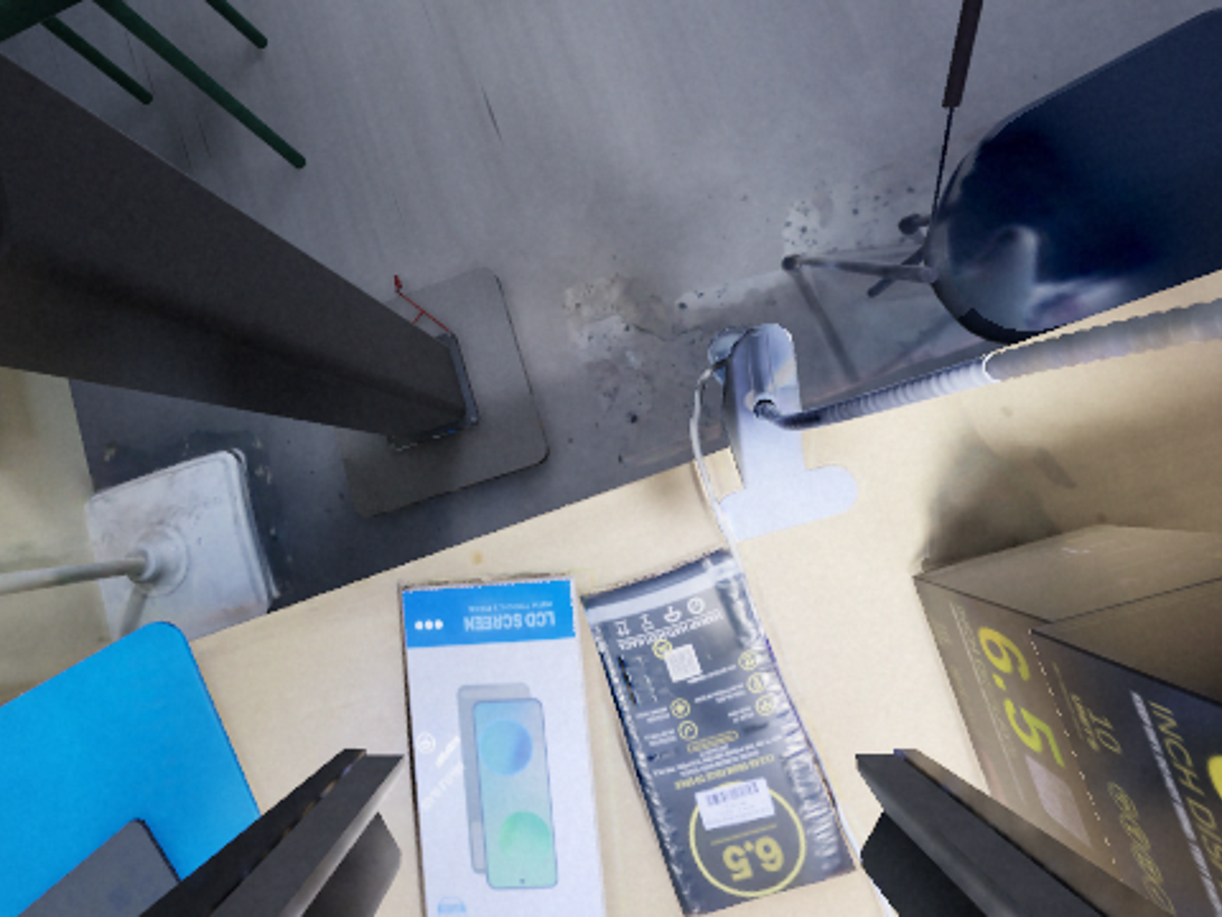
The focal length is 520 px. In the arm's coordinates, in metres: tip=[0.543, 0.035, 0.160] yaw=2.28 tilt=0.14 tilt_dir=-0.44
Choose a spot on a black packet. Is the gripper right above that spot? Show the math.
Black packet: at (724, 839)
Going straight down, the gripper lands at: (645, 598)
Error right in the picture: about 0.040 m
Error up in the picture: about -0.119 m
Picture right, in the arm's axes = (cos(yaw), sin(yaw)) = (cos(2.28), sin(2.28)) = (-0.651, 0.759)
Picture up, in the arm's axes = (-sin(yaw), cos(yaw)) = (-0.759, -0.651)
Move = error right * picture right + error up * picture up = 0.040 * (-0.651, 0.759) + (-0.119) * (-0.759, -0.651) = (0.064, 0.108) m
New position = tip + move = (0.543, 0.035) + (0.064, 0.108) = (0.607, 0.143) m
Length of the move = sqrt(0.064^2 + 0.108^2) = 0.126 m
Lined up (within 0.02 m)? 0.126 >= 0.02, so no
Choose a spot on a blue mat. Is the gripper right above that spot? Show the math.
Blue mat: at (19, 770)
Going straight down, the gripper lands at: (645, 598)
Error right in the picture: about -0.388 m
Error up in the picture: about -0.118 m
Picture right, in the arm's axes = (cos(yaw), sin(yaw)) = (cos(2.28), sin(2.28)) = (-0.651, 0.759)
Picture up, in the arm's axes = (-sin(yaw), cos(yaw)) = (-0.759, -0.651)
Move = error right * picture right + error up * picture up = -0.388 * (-0.651, 0.759) + (-0.118) * (-0.759, -0.651) = (0.342, -0.218) m
New position = tip + move = (0.543, 0.035) + (0.342, -0.218) = (0.885, -0.183) m
Length of the move = sqrt(0.342^2 + (-0.218)^2) = 0.406 m
Lined up (within 0.02 m)? 0.406 >= 0.02, so no
